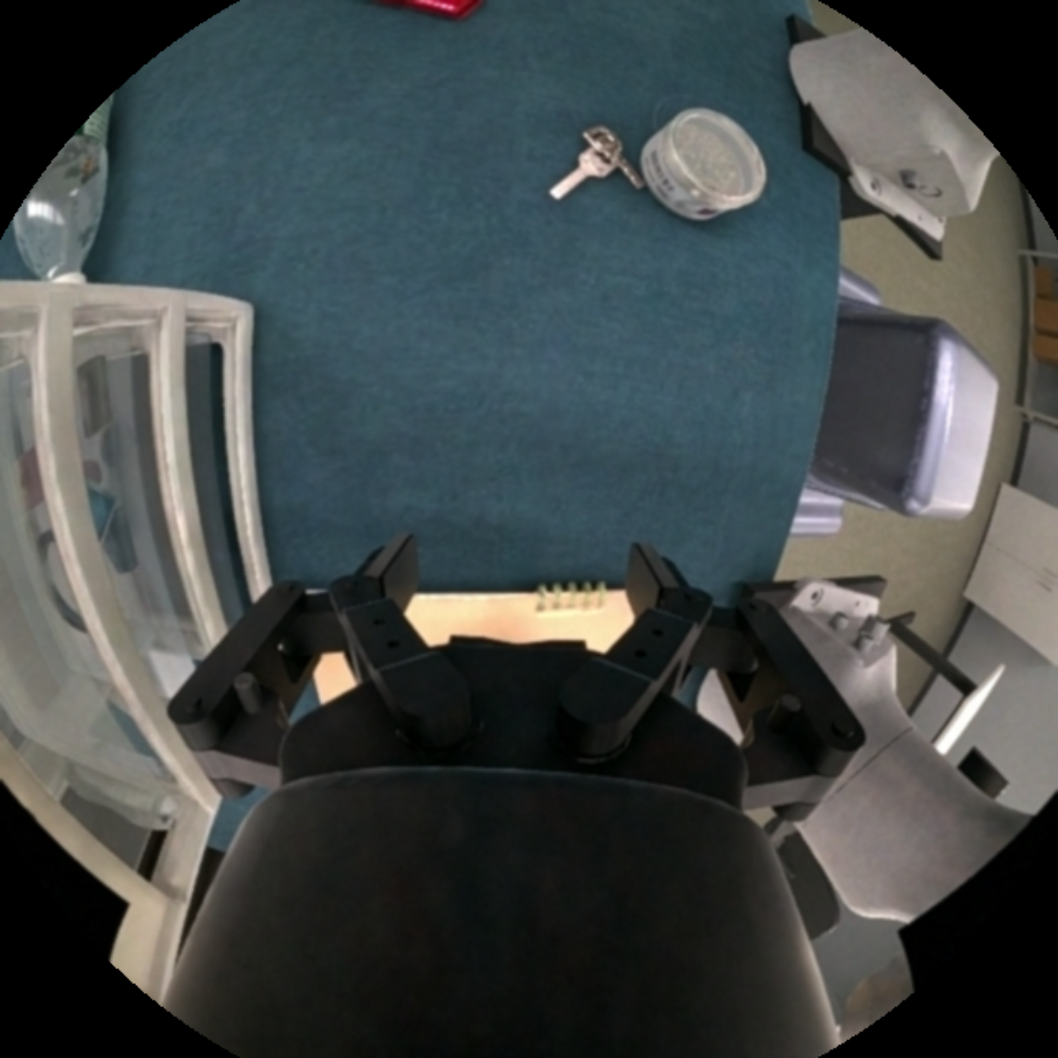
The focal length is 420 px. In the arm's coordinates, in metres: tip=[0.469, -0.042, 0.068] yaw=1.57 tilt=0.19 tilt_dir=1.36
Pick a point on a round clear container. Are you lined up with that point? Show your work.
Round clear container: pixel (676, 195)
Going straight down, the gripper lands at: (499, 494)
Error right in the picture ≈ 0.084 m
Error up in the picture ≈ 0.172 m
Picture right, in the arm's axes = (cos(yaw), sin(yaw)) = (cos(1.57), sin(1.57)) = (0.001, 1.000)
Picture up, in the arm's axes = (-sin(yaw), cos(yaw)) = (-1.000, 0.001)
Move = error right × picture right + error up × picture up = 0.084 × (0.001, 1.000) + 0.172 × (-1.000, 0.001) = (-0.172, 0.084) m
Target = tip + move = (0.469, -0.042) + (-0.172, 0.084) = (0.297, 0.042) m
Length of the move = √((-0.172)² + 0.084²) = 0.191 m
Lined up (within 0.02 m)? 0.191 ≥ 0.02, so no
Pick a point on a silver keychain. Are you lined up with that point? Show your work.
Silver keychain: pixel (587, 159)
Going straight down, the gripper lands at: (499, 494)
Error right in the picture ≈ 0.038 m
Error up in the picture ≈ 0.189 m
Picture right, in the arm's axes = (cos(yaw), sin(yaw)) = (cos(1.57), sin(1.57)) = (0.001, 1.000)
Picture up, in the arm's axes = (-sin(yaw), cos(yaw)) = (-1.000, 0.001)
Move = error right × picture right + error up × picture up = 0.038 × (0.001, 1.000) + 0.189 × (-1.000, 0.001) = (-0.189, 0.038) m
Target = tip + move = (0.469, -0.042) + (-0.189, 0.038) = (0.280, -0.004) m
Length of the move = √((-0.189)² + 0.038²) = 0.193 m
Lined up (within 0.02 m)? 0.193 ≥ 0.02, so no
